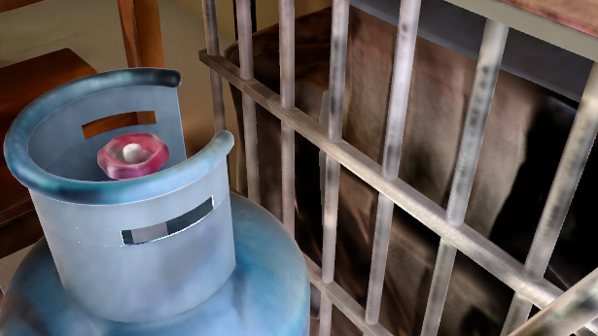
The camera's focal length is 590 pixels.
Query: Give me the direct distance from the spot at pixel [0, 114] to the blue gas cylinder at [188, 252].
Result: approx 25 inches
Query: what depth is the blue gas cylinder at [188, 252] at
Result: Roughly 20 inches from the viewpoint.
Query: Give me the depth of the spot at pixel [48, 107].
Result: Roughly 21 inches from the viewpoint.
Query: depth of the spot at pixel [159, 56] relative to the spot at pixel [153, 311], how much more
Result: Close to 12 inches.
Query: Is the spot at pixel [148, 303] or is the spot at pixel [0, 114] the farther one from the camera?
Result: I think the spot at pixel [0, 114].
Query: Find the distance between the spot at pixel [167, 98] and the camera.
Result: It's 23 inches away.
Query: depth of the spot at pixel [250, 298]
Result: 22 inches.
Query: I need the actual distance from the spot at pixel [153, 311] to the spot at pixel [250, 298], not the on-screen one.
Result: It comes to 4 inches.
